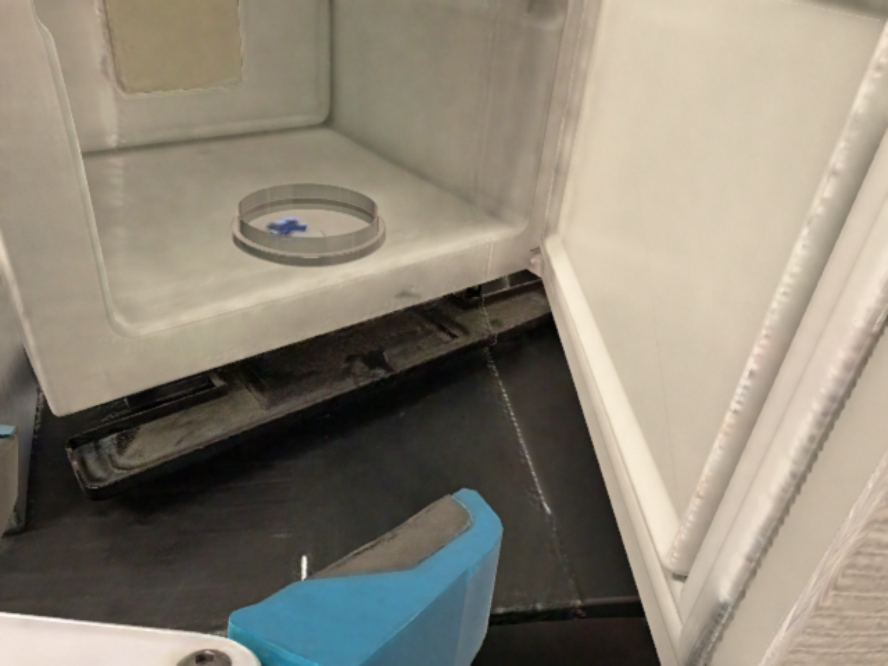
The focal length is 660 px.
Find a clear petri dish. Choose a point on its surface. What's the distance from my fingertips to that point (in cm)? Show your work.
Where the fingertips would meet: at (250, 484), depth: about 19.5 cm
Clear petri dish: at (333, 211), depth: about 45.0 cm
Forward = object depth - fingertip depth = 45.0 - 19.5 = 25.5 cm
Right of the fingertips: about -1.8 cm
Down from the fingertips: about -12.8 cm
Distance = sqrt(forward^2 + right^2 + down^2) = sqrt(25.5^2 + (-1.8)^2 + (-12.8)^2) = 28.6 cm
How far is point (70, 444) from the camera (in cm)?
30.9
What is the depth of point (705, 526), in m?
0.20
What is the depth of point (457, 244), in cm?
42.6
